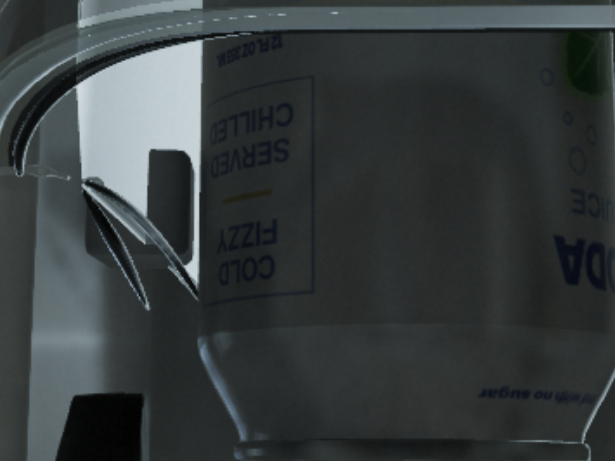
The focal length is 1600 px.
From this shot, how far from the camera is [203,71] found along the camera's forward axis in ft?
0.82

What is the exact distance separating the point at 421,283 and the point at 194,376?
94 millimetres

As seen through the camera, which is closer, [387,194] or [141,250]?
[387,194]

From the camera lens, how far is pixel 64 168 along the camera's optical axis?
0.24 meters

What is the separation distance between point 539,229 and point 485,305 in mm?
14

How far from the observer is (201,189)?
248mm

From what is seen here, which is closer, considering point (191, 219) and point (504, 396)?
point (504, 396)

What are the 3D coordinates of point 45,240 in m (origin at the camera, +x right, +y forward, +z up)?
(-0.038, 0.230, -0.001)

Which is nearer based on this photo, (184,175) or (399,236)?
(399,236)

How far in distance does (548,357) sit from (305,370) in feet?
0.11

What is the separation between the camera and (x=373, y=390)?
22.2 cm

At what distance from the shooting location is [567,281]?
0.23 metres

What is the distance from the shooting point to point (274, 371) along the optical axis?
0.746ft

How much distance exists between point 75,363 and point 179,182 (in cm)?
3.3

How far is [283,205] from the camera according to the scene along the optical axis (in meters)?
0.23

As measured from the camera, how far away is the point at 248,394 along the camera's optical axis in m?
0.23

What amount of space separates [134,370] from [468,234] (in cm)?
8.3

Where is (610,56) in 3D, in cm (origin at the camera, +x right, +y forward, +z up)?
(4.7, 24.7, 2.7)

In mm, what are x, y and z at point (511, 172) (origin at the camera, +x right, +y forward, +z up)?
(29, 224, 8)

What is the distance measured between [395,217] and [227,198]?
0.094ft

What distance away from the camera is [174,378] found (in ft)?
0.99
